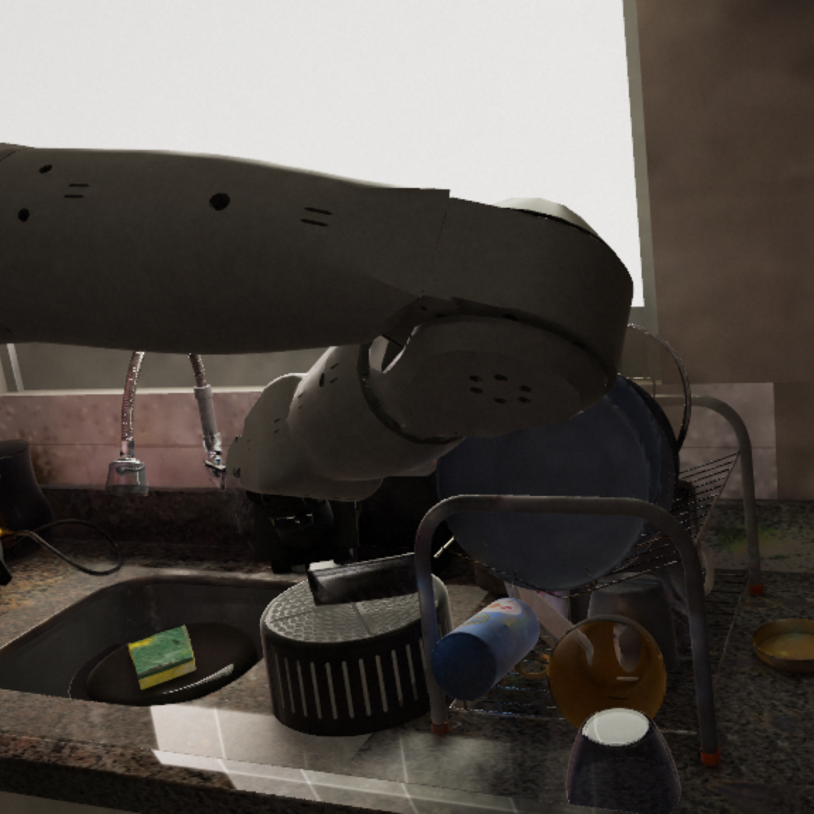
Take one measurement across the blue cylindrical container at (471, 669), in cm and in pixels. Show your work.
Actual size ≈ 6.4 cm
Edges: (462, 623), (508, 672)
Size in the image = √((508 - 462)² + (672 - 623)²) = 67 px
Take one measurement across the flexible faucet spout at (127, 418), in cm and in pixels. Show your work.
Actual size ≈ 16.7 cm
Edges: (127, 372), (127, 497)
Size in the image = 497 - 372 = 125 px
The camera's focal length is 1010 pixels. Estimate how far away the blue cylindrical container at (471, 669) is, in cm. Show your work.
Depth = focal length × actual size / size in the image = 1010 × 6.4 / 67 = 96.5 cm
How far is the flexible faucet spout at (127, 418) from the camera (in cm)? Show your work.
Depth = focal length × actual size / size in the image = 1010 × 16.7 / 125 = 134.9 cm
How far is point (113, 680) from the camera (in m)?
1.294
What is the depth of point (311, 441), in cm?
70.4
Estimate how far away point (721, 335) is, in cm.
126.1
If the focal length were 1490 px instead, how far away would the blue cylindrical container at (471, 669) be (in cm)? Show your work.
Depth = focal length × actual size / size in the image = 1490 × 6.4 / 67 = 142.3 cm
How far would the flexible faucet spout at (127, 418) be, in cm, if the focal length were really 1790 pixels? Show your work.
Depth = focal length × actual size / size in the image = 1790 × 16.7 / 125 = 239.1 cm
